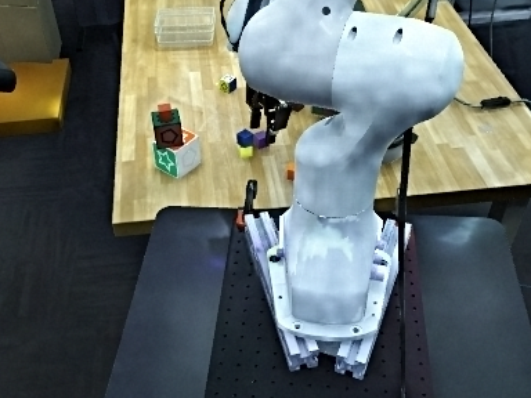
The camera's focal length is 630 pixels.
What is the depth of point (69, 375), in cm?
187.9
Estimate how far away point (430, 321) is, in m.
0.95
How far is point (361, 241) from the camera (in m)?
0.85
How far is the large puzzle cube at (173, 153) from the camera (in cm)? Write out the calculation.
Actual size ~ 9.6 cm
Opposite edges: (154, 157), (200, 150)
Size in pixels = sqrt((200 - 154)**2 + (157 - 150)**2) = 47 px
Depth = focal length * actual size / size in pixels = 630 * 9.6 / 47 = 128.7 cm
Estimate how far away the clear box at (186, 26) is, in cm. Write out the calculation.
Actual size ~ 15.7 cm
Opposite edges: (153, 26), (214, 26)
Size in pixels = 214 - 153 = 61 px
Depth = focal length * actual size / size in pixels = 630 * 15.7 / 61 = 162.1 cm
